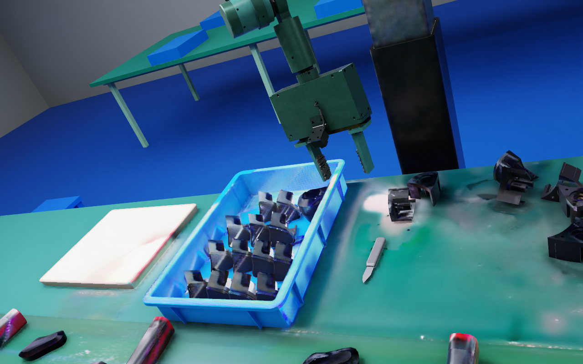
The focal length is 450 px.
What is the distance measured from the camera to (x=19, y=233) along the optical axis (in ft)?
5.046

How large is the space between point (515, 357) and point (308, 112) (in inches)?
18.21

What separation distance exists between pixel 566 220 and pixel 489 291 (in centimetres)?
20.1

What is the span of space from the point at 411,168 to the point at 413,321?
0.515 meters

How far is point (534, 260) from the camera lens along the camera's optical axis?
711 millimetres

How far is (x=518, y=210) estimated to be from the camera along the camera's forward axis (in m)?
0.816

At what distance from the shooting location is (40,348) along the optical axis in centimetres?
92.9

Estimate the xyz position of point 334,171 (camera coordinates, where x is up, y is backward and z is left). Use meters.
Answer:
(0.023, -1.016, -0.097)

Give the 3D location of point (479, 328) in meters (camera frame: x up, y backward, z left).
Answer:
(-0.210, -0.645, -0.269)

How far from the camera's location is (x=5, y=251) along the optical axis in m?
1.449

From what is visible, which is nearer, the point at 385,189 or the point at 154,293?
the point at 154,293

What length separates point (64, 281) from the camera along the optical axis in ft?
3.670

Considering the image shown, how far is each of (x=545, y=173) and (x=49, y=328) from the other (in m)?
1.100

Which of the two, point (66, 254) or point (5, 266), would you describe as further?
point (5, 266)

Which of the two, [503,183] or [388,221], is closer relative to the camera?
[503,183]

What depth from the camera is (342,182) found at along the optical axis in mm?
1050

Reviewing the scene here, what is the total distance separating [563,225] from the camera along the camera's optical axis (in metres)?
0.751
